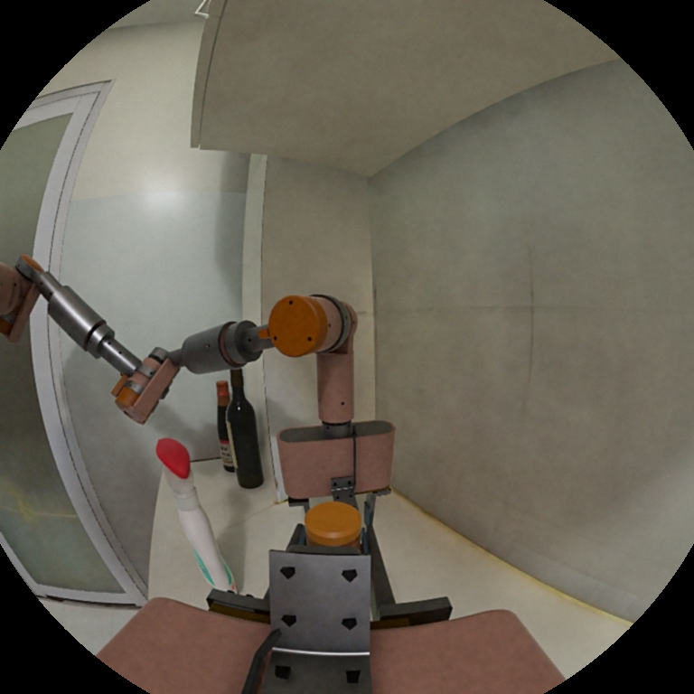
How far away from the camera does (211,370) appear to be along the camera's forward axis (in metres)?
0.335

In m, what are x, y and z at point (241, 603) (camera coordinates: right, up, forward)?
(-0.038, -0.094, 0.064)

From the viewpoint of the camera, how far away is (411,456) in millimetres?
535

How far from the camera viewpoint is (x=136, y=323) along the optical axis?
0.592m

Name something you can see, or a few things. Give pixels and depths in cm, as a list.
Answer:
- dark bottle [236,418]: 56.3 cm
- white spray bottle [204,558]: 24.2 cm

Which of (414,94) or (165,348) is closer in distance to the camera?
(414,94)

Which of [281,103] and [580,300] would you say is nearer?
[580,300]

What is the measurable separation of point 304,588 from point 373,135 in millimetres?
588

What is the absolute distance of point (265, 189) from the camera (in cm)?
48.0

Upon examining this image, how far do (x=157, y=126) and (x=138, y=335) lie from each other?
0.668 meters

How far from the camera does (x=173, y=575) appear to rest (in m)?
0.282

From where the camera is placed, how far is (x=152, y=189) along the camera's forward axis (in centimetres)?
56.0

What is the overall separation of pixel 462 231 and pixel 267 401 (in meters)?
0.471

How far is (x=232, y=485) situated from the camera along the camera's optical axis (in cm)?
59.5

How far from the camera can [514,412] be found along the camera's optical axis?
332 millimetres

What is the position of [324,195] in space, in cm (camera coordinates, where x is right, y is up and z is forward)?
(-4.9, 33.7, 54.8)

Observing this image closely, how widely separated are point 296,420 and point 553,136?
0.671 meters

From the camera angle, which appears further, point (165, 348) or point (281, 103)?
point (165, 348)
